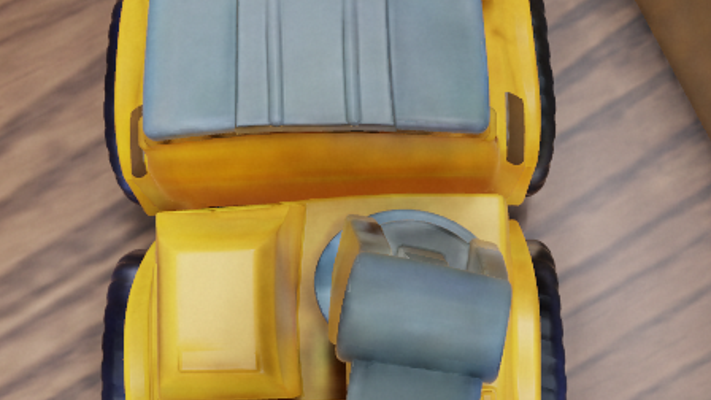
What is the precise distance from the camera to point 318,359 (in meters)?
0.167

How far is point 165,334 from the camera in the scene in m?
0.148

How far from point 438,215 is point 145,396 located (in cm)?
4.5

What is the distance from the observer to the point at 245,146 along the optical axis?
0.515 feet

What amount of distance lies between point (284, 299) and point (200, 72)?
28mm

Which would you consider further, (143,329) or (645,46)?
(645,46)

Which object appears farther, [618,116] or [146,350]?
[618,116]

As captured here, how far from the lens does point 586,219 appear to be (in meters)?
0.215

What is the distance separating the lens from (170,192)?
0.180 m

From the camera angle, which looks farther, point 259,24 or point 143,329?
point 143,329

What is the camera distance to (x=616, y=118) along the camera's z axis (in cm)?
21.8

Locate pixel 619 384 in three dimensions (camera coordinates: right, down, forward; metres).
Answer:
(0.042, 0.029, 0.210)

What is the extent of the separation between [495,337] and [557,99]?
97 millimetres

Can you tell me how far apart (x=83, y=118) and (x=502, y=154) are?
80 mm

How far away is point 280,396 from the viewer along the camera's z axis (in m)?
0.153

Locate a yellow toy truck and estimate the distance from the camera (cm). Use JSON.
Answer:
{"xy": [408, 376], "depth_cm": 13.3}

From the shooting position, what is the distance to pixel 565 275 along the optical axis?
213mm

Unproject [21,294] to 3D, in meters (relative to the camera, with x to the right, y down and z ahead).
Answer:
(-0.053, 0.015, 0.216)
